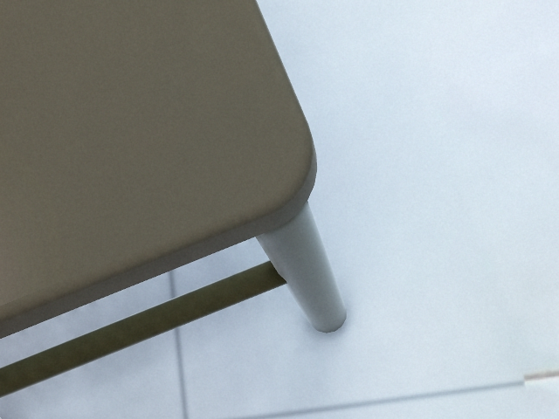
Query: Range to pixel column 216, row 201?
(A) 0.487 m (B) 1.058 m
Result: (B)
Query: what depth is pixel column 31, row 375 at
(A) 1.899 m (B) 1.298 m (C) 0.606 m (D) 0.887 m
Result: (B)
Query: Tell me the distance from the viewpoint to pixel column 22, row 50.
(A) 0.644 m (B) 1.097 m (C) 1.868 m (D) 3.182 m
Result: (B)
